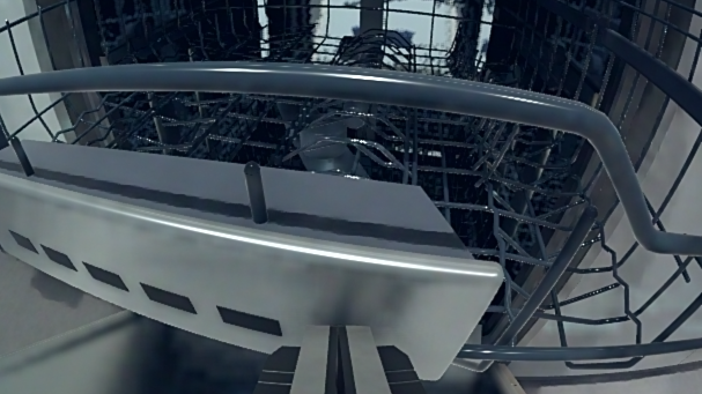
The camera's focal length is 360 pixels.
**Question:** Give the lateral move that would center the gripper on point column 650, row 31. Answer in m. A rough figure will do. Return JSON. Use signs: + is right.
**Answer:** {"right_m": 0.26}

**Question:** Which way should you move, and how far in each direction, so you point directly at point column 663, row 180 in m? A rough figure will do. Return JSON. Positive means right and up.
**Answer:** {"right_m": 0.30, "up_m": 0.04}

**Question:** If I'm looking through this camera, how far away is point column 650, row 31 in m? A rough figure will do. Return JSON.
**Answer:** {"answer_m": 0.19}

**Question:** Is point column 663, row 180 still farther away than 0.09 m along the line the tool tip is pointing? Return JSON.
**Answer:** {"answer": true}

